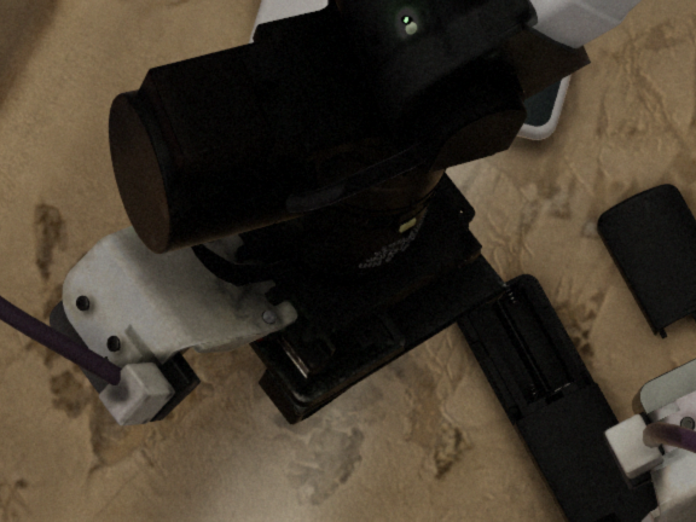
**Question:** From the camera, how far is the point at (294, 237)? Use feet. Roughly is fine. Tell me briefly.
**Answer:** The point at (294, 237) sits 4 feet from the camera.

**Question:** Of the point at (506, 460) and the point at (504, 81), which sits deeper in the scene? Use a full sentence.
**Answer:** Of the point at (506, 460) and the point at (504, 81), the one farther from the camera is the point at (506, 460).

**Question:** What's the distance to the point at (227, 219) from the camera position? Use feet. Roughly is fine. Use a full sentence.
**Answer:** The estimated depth of the point at (227, 219) from the camera is 4 feet.

